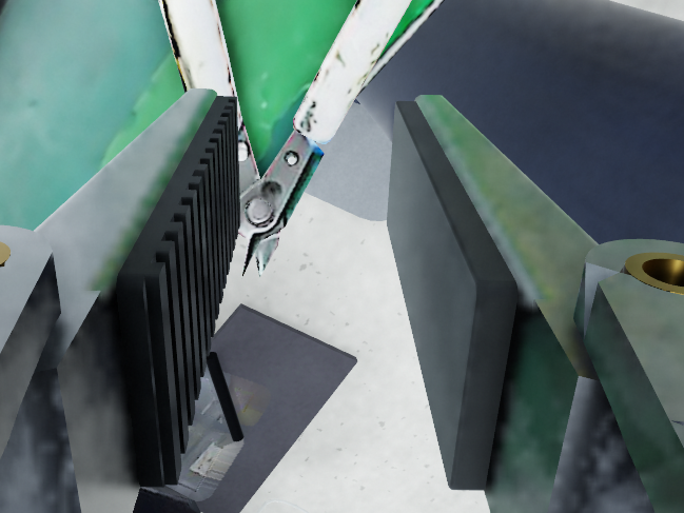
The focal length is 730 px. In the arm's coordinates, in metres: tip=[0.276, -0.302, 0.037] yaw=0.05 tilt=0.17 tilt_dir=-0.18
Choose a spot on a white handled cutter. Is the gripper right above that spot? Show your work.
White handled cutter: at (358, 60)
Spot straight below the gripper: (255, 41)
Error right in the picture ≈ 0.027 m
Error up in the picture ≈ -0.003 m
Picture right, in the arm's axes = (cos(yaw), sin(yaw)) = (cos(0.05), sin(0.05)) = (0.999, 0.050)
Picture up, in the arm's axes = (-sin(yaw), cos(yaw)) = (-0.050, 0.999)
Move = error right × picture right + error up × picture up = 0.027 × (0.999, 0.050) + (-0.003) × (-0.050, 0.999) = (0.027, -0.002) m
Target = tip + move = (0.276, -0.302) + (0.027, -0.002) = (0.303, -0.304) m
Distance to move = √(0.027² + (-0.002)²) = 0.027 m
Lined up (within 0.02 m)? 0.027 ≥ 0.02, so no
